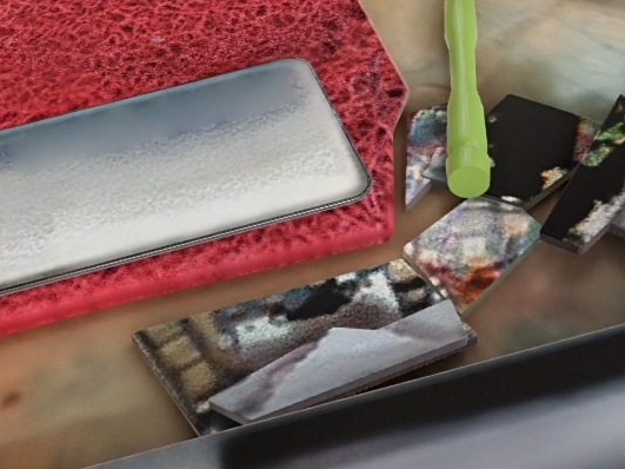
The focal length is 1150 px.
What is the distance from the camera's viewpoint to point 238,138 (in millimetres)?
382

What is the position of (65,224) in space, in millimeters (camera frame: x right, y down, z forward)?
(-77, -3, 363)

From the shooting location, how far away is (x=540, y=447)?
273mm

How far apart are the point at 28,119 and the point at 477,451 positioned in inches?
8.26

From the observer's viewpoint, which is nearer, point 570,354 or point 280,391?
point 570,354

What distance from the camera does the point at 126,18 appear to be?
0.437 metres

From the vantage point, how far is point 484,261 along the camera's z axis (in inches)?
13.65

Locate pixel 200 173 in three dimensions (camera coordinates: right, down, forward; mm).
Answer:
(-36, -20, 373)

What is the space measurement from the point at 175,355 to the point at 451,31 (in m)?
0.157

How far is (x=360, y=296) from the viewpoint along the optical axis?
34.3cm

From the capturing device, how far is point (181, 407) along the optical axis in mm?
323

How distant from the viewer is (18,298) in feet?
1.145

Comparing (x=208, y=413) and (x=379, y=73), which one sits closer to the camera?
(x=208, y=413)

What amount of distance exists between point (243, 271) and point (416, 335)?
0.061m

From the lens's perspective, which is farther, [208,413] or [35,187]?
[35,187]

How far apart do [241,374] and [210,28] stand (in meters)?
0.154

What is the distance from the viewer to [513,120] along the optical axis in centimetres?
38.3
